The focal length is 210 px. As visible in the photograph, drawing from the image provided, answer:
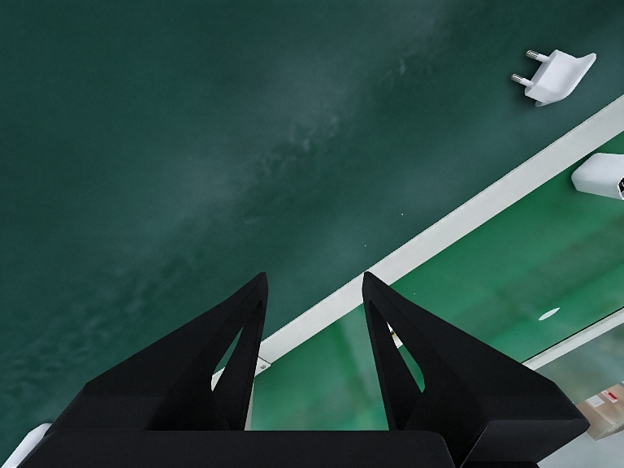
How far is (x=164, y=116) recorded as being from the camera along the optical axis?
15.8cm

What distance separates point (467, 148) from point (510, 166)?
0.205 feet

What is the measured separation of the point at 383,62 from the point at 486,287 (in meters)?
0.330

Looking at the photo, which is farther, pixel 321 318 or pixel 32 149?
pixel 321 318

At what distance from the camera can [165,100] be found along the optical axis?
154 millimetres

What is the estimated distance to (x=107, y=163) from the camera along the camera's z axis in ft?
0.542

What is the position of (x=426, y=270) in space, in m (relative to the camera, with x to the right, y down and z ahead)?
(0.150, 0.049, 0.282)

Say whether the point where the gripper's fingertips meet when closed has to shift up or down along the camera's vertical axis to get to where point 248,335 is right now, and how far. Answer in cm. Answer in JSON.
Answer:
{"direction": "down", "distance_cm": 2.0}

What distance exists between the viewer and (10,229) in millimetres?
173

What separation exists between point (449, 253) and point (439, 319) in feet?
0.820

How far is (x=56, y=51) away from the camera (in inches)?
5.31

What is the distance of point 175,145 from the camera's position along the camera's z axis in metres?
0.168

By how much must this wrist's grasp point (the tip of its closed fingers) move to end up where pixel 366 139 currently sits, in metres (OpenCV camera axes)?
(0.046, -0.109, 0.073)

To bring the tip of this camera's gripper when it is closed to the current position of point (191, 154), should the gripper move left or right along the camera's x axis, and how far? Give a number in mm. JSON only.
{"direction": "left", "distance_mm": 99}

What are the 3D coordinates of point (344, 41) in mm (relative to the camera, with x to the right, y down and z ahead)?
(24, -141, 157)

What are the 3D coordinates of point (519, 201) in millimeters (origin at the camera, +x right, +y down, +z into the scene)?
(249, -40, 257)

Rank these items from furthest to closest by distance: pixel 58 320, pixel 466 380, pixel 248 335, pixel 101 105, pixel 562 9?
1. pixel 58 320
2. pixel 562 9
3. pixel 101 105
4. pixel 248 335
5. pixel 466 380

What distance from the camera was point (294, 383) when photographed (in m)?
0.340

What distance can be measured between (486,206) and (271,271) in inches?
9.96

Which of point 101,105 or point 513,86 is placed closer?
point 101,105

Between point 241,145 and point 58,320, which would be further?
point 58,320

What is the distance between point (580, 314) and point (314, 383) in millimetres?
508

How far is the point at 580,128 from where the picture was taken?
22.1 cm

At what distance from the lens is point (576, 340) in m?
0.427

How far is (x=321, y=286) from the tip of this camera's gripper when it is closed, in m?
0.143

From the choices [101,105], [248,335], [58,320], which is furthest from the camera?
[58,320]

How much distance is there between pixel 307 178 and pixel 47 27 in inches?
7.29
